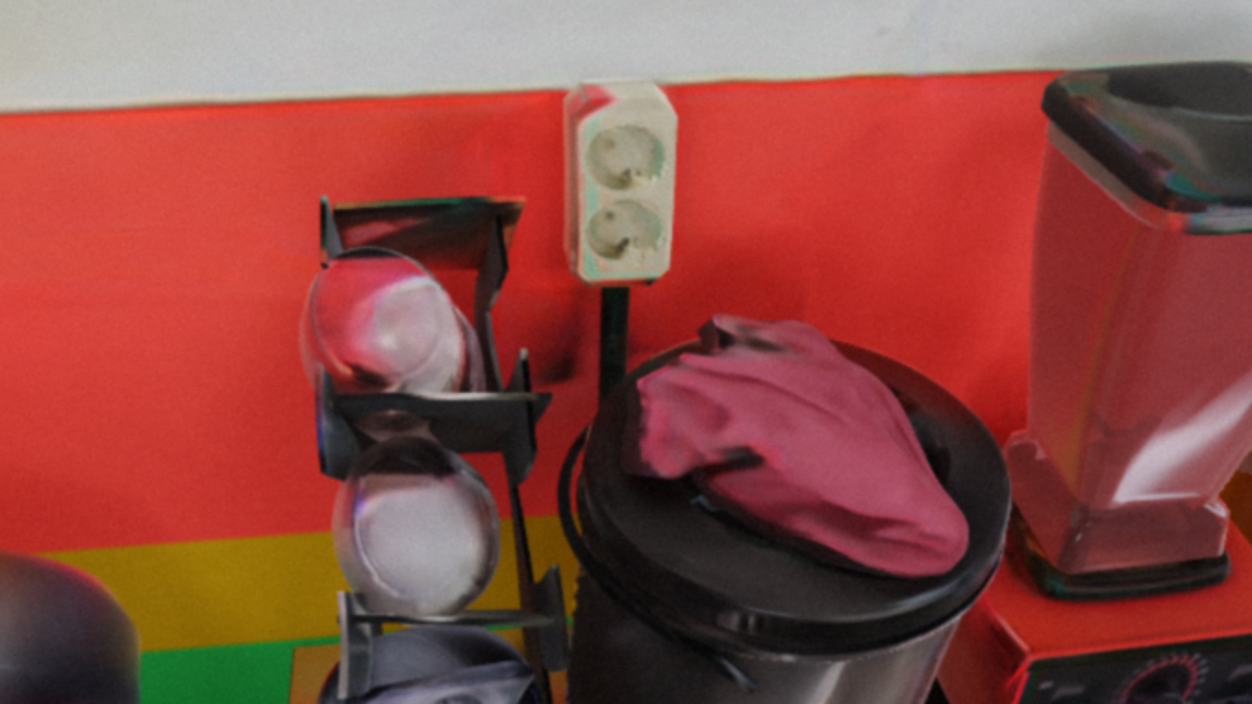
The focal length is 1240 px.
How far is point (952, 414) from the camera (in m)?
0.651
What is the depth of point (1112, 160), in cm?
57.8
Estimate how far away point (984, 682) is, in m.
0.698
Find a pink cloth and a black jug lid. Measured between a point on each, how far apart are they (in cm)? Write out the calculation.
Pink cloth: pixel (732, 417), depth: about 58.6 cm
Black jug lid: pixel (1164, 112), depth: about 57.8 cm
Difference across the image: about 24.6 cm
Depth difference = 58.6 - 57.8 = 0.8 cm
Total distance = sqrt(difference across the image^2 + depth difference^2) = sqrt(24.6^2 + 0.8^2) = 24.6 cm
